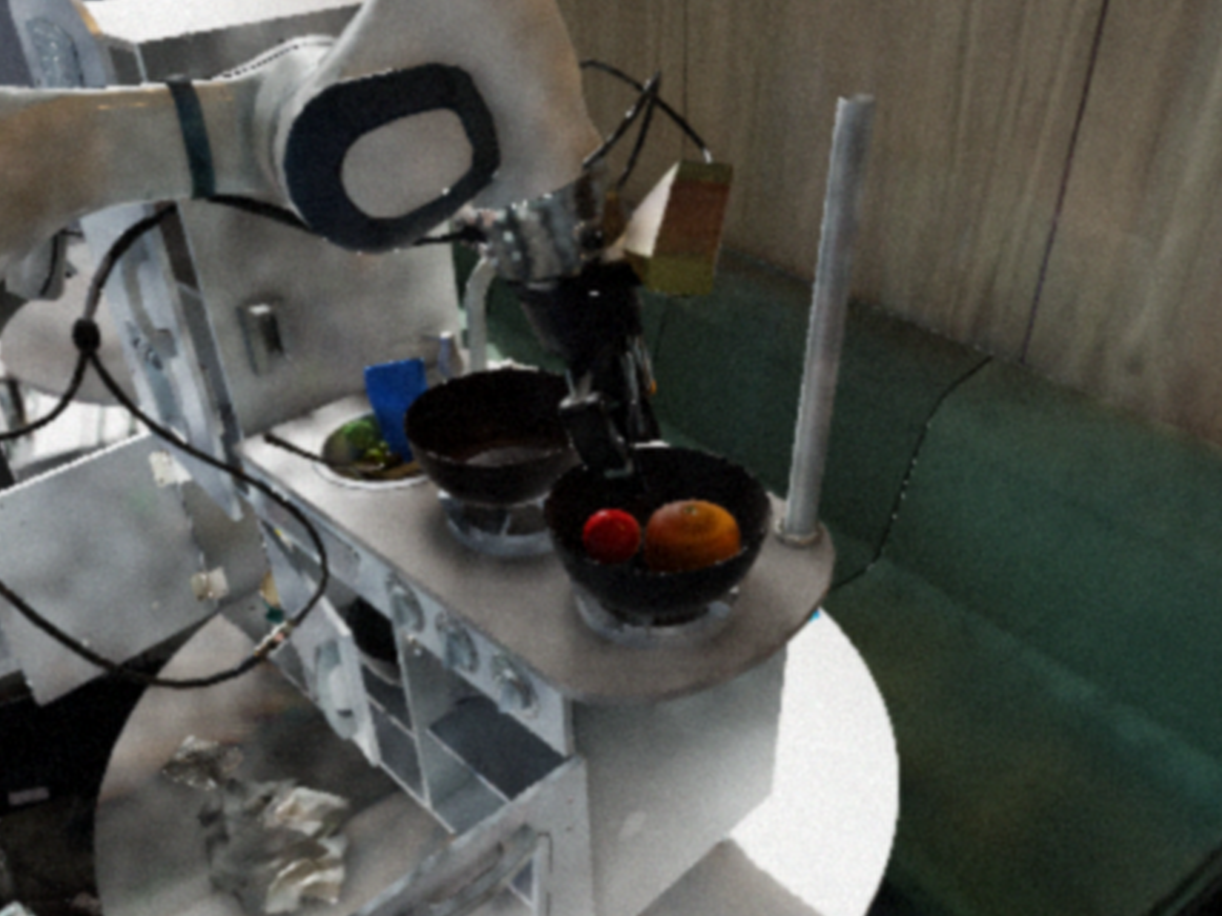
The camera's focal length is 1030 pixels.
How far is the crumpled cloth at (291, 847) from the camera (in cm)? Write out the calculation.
Physical span ≈ 16.0 cm
Edges: (206, 844), (345, 849)
Span in pixels = sqrt((345 - 206)^2 + (849 - 844)^2) = 139 px
Depth = focal length * physical span / span in pixels = 1030 * 16.0 / 139 = 118.6 cm
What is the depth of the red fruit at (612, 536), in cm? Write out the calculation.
Physical span ≈ 4.4 cm
Edges: (584, 536), (641, 536)
Span in pixels = 641 - 584 = 57 px
Depth = focal length * physical span / span in pixels = 1030 * 4.4 / 57 = 79.5 cm
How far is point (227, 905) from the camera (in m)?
1.13
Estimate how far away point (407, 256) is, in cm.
110.6
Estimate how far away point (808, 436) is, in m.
0.82
